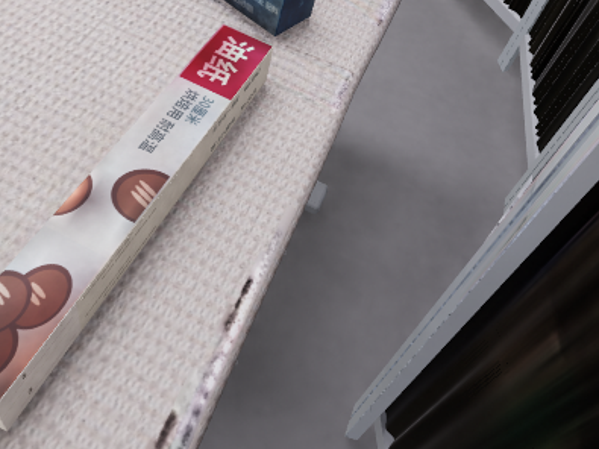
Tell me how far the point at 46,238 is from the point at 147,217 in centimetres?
5.8

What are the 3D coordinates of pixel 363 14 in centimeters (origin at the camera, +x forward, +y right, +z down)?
(57.1, 5.7, -19.0)

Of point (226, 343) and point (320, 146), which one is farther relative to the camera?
point (320, 146)

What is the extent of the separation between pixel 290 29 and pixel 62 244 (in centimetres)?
29.2

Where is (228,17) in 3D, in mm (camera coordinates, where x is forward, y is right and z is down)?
(532, -61, -176)

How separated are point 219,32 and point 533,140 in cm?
111.8

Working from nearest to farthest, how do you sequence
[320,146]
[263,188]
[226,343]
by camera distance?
1. [226,343]
2. [263,188]
3. [320,146]

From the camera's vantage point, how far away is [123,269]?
37.3cm

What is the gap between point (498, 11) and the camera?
1.720m

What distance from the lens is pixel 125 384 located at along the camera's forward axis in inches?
13.57

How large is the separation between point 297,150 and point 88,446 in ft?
0.790

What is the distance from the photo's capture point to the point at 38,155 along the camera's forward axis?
1.364 ft

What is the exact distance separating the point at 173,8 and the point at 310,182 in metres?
0.203

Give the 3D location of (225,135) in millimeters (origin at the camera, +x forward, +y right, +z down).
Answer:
(453, -53, -64)

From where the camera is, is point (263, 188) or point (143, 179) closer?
point (143, 179)

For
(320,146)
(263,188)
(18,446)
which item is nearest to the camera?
(18,446)

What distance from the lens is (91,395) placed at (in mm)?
338

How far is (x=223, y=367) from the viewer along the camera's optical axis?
14.31 inches

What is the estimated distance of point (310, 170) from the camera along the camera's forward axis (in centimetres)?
45.6

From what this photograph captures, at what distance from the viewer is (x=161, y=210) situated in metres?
0.391

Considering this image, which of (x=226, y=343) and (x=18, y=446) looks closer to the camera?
(x=18, y=446)

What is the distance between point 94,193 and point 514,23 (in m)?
1.573

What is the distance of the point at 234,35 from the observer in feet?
1.523
